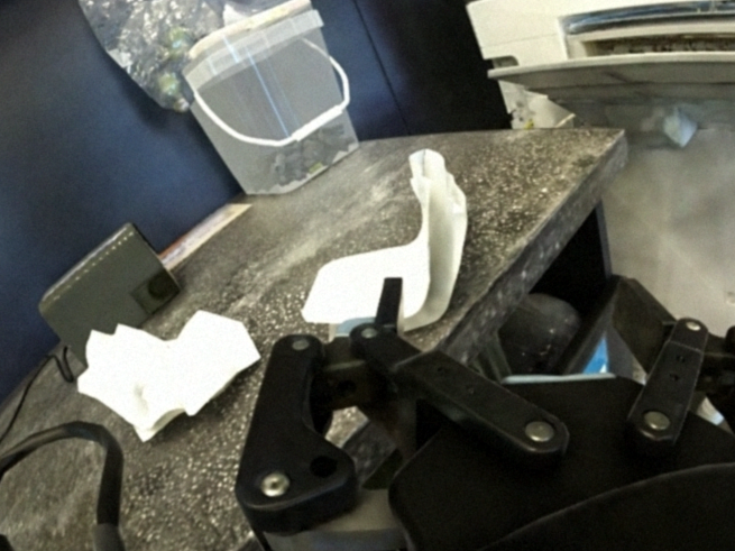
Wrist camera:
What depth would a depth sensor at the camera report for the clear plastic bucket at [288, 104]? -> 0.557 metres.
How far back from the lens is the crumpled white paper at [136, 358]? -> 0.278 metres.
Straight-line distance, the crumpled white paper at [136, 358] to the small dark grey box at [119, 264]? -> 0.208 metres.
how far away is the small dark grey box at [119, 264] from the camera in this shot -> 0.436 metres.
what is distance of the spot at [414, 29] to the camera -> 0.929 metres.
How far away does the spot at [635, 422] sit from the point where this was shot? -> 0.070 metres.
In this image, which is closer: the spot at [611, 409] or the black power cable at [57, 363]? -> The spot at [611, 409].
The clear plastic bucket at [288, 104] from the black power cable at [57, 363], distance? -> 0.488 metres.
